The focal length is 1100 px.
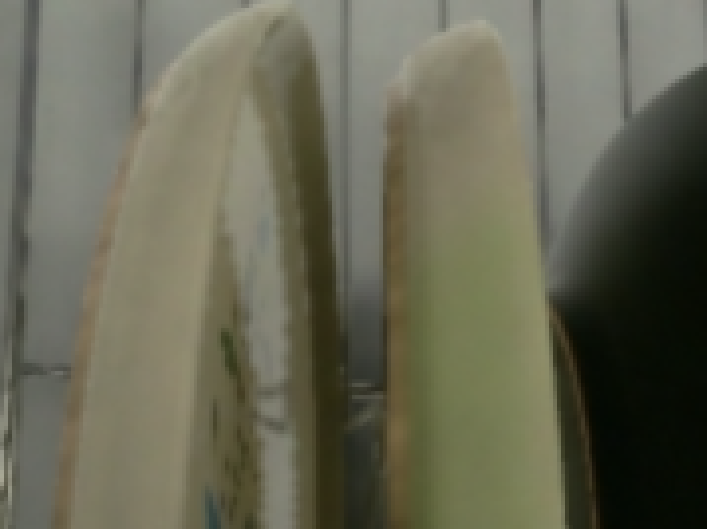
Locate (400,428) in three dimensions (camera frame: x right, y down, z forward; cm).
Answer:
(0.5, 1.8, 11.8)

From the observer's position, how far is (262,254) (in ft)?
0.633

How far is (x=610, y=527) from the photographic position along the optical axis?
0.157 meters

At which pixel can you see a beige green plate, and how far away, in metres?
(499, 463), 0.108 metres

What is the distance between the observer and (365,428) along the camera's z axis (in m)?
0.326

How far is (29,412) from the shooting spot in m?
0.293

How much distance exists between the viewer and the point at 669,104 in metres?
0.191

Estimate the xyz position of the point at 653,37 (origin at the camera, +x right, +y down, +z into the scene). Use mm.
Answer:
(99, -75, 396)

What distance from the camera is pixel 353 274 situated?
0.337m

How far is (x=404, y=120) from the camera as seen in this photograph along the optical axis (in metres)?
0.153

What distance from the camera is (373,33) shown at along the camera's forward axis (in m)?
0.359
